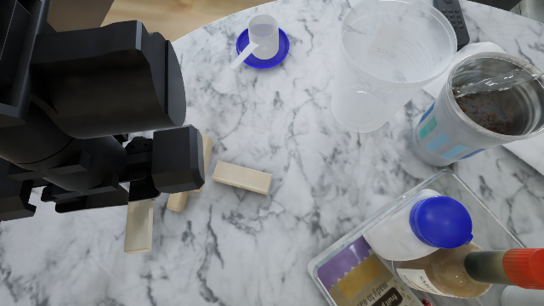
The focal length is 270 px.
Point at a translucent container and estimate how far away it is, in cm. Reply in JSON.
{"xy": [370, 91], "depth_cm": 28.4}
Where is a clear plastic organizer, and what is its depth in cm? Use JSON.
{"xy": [490, 232], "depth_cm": 23.3}
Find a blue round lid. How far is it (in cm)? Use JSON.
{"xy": [284, 51], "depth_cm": 44.1}
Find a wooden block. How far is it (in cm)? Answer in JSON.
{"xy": [143, 241], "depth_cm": 29.7}
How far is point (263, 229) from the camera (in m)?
0.345
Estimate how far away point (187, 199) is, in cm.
36.2
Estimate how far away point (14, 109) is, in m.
0.121
